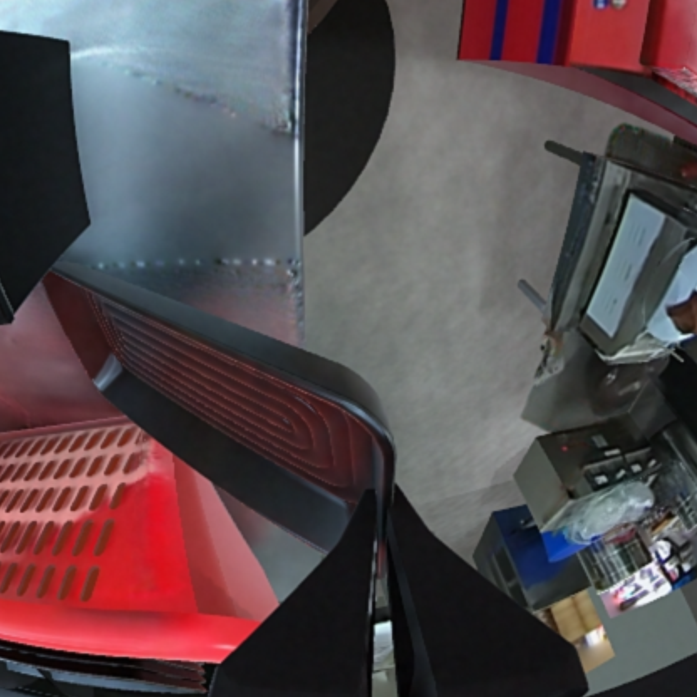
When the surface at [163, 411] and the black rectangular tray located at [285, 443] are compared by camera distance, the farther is the surface at [163, 411].
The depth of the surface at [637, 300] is 0.80 m.
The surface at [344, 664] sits 0.04 m from the camera.
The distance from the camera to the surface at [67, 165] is 0.13 m.
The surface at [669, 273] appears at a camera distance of 0.69 m.
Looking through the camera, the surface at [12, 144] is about 0.08 m away.
